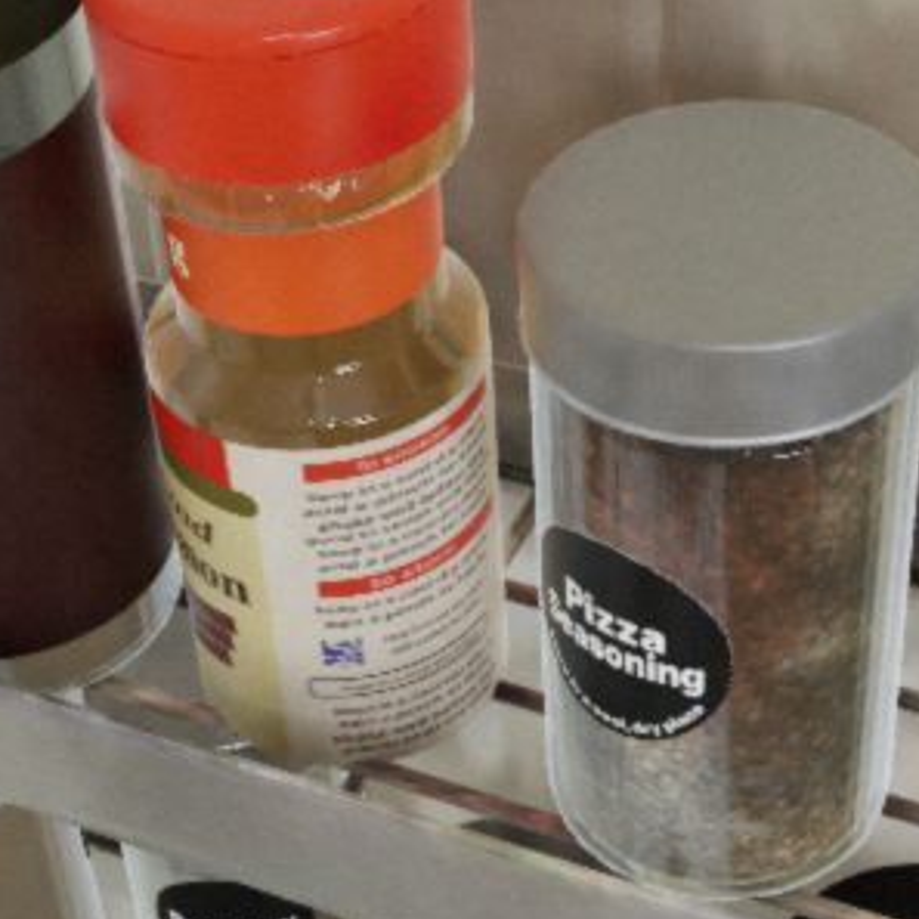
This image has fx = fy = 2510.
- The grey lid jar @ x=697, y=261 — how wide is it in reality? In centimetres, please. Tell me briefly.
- In reality, the grey lid jar @ x=697, y=261 is 4.2 cm wide.
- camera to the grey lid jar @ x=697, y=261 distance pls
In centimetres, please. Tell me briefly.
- The grey lid jar @ x=697, y=261 has a depth from the camera of 25.8 cm.
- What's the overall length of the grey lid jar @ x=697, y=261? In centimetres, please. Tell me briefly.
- In real life, the grey lid jar @ x=697, y=261 is about 9.6 cm long.
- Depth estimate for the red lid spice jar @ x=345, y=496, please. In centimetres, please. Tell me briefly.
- The red lid spice jar @ x=345, y=496 appears at a camera distance of 30.5 cm.
